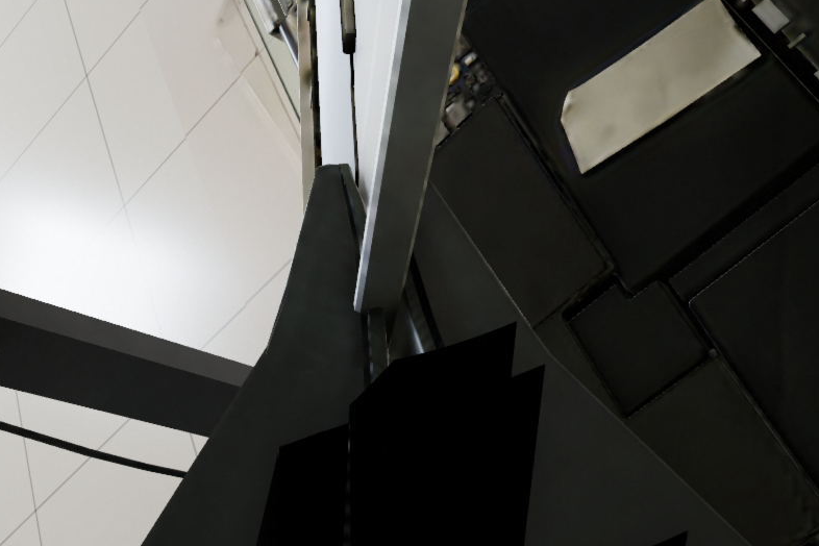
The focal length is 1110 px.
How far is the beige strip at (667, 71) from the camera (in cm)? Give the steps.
Physical size ≈ 5.2 cm
Edges: (568, 139), (737, 25)
Size in the image = √((737 - 568)² + (139 - 25)²) = 204 px
Distance = focal length × physical size / size in the image = 1110 × 5.2 / 204 = 28.3 cm
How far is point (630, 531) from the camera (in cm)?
6.5
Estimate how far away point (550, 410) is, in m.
0.076
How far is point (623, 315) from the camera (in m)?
0.279
